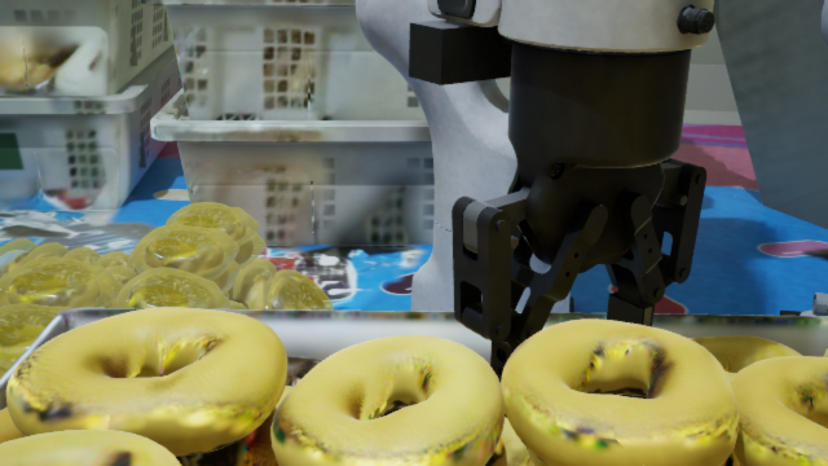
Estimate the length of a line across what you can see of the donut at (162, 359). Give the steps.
Actual size ≈ 9.2 cm
Edges: (15, 368), (283, 390)
Size in pixels = √((283 − 15)² + (390 − 368)²) = 269 px
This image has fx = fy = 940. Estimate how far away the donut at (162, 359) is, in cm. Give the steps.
Depth = focal length × actual size ÷ size in pixels = 940 × 9.2 ÷ 269 = 32.1 cm
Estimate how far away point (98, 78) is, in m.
1.267
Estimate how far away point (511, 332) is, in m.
0.410
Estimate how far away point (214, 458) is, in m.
0.319
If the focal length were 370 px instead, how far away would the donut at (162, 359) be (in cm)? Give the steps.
Depth = focal length × actual size ÷ size in pixels = 370 × 9.2 ÷ 269 = 12.7 cm
